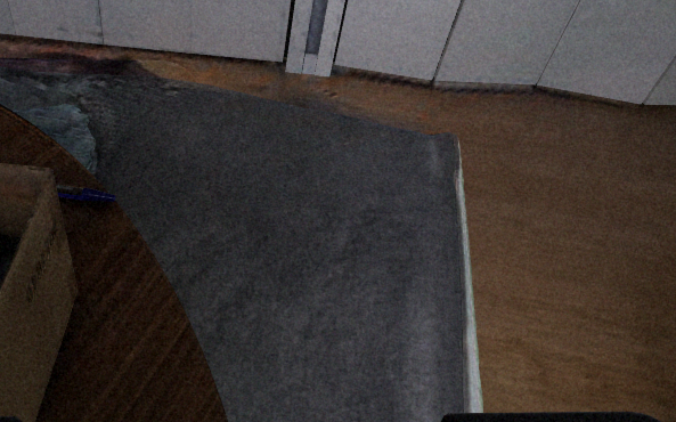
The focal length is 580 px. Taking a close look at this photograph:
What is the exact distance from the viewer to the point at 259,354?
89.1 cm

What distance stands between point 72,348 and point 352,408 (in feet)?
2.019

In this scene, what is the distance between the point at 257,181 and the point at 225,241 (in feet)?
0.619

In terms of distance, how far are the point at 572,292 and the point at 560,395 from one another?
0.346 meters

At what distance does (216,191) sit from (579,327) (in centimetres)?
108.4

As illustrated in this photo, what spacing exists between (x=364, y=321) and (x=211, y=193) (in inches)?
15.20

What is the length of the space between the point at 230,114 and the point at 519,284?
3.140ft

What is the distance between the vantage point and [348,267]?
3.511 feet

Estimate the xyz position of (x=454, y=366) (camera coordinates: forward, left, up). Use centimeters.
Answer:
(101.3, -17.8, -25.9)

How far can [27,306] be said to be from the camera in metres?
0.262

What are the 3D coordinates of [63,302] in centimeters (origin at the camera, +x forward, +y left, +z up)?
(32.3, 16.8, -5.5)

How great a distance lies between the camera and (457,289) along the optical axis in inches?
44.73

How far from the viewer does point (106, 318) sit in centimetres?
34.7

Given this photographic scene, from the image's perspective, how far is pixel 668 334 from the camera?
174.7 cm

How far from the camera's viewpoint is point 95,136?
118.8 centimetres

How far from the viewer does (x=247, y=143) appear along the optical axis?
4.163 ft

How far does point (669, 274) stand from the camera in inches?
75.20

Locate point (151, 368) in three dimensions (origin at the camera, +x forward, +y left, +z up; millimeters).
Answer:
(331, 114, -96)
